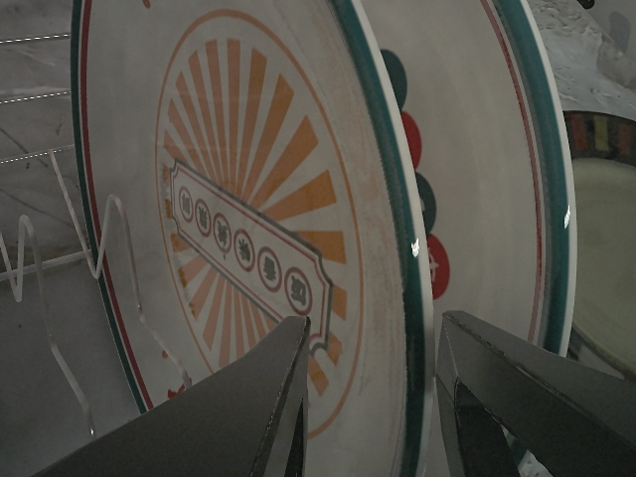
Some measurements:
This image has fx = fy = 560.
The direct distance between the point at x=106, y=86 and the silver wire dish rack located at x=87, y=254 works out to 7.4 centimeters.
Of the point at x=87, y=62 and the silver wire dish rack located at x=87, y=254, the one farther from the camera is the silver wire dish rack located at x=87, y=254.
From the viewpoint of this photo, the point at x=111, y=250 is 24.0 centimeters away.
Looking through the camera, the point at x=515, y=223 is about 11.5 centimeters away.
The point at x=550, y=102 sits 9.3 centimeters from the camera.
